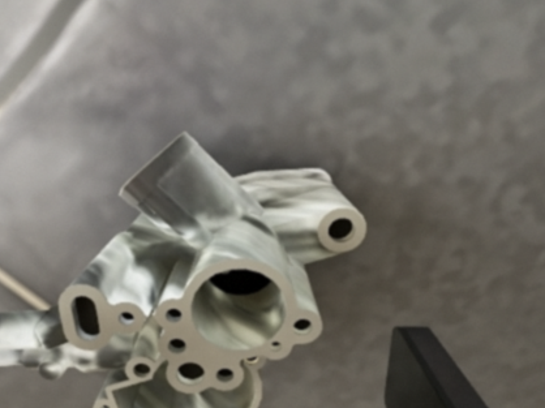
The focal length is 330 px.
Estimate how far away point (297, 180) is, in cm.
13.3
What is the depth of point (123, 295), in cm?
8.5
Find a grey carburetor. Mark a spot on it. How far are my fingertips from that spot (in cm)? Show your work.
Where the fingertips would meet: pixel (197, 327), depth ≈ 8.4 cm
Grey carburetor: pixel (222, 256), depth ≈ 8.1 cm
Ahead = object depth - fingertip depth = 8.1 - 8.4 = -0.3 cm
Right of the fingertips ≈ 0.7 cm
Down from the fingertips ≈ -1.9 cm
Straight-line distance = √(ahead² + right² + down²) = √((-0.3)² + 0.7² + (-1.9)²) = 2.0 cm
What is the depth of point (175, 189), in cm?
9.5
